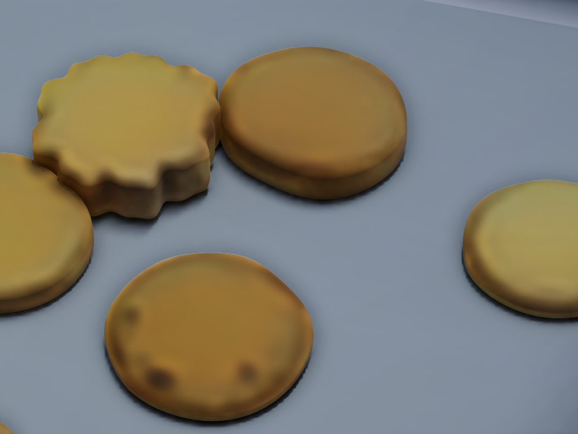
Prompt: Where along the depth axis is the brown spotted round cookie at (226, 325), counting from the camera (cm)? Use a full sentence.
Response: The depth of the brown spotted round cookie at (226, 325) is 50.1 cm.

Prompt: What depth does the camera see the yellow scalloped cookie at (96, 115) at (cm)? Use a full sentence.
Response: Measured from the camera, the yellow scalloped cookie at (96, 115) is 53.8 cm away.

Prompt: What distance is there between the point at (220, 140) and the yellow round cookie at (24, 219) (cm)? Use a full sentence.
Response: Measured point to point, the point at (220, 140) and the yellow round cookie at (24, 219) are 5.5 cm apart.

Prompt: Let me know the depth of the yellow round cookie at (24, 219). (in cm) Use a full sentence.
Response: The yellow round cookie at (24, 219) appears at a camera distance of 52.3 cm.

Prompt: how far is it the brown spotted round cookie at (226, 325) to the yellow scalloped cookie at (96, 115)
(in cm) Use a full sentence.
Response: distance from the brown spotted round cookie at (226, 325) to the yellow scalloped cookie at (96, 115) is roughly 6.7 cm

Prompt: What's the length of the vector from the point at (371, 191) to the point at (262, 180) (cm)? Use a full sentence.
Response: A string stretched from the point at (371, 191) to the point at (262, 180) would measure 2.5 cm.

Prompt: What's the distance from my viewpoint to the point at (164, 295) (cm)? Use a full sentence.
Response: The point at (164, 295) is at a depth of 50.7 cm.

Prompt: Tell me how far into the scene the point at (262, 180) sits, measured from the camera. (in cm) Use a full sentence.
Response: In this image, the depth of the point at (262, 180) is roughly 54.1 cm.

